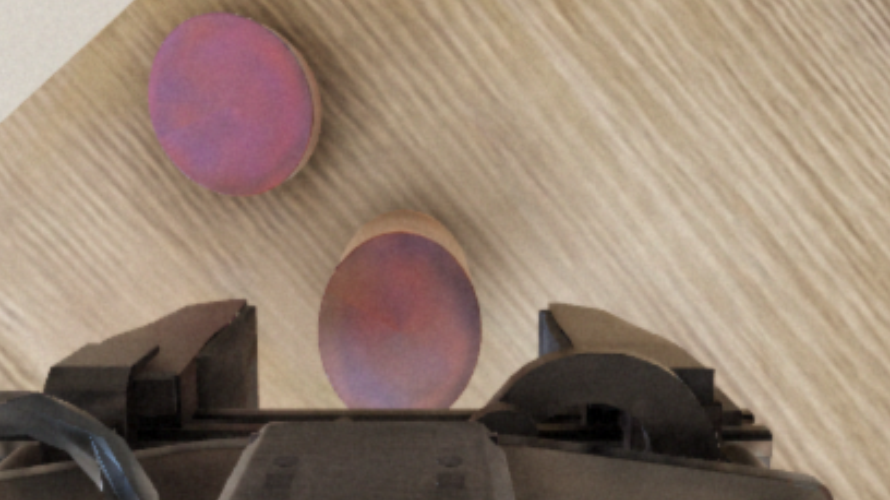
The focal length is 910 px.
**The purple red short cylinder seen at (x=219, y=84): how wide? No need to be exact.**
4 cm

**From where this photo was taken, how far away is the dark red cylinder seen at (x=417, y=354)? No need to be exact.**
19 cm

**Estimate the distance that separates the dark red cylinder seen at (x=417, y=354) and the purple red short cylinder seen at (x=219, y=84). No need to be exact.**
7 cm

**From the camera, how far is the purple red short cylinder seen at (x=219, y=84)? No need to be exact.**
20 cm

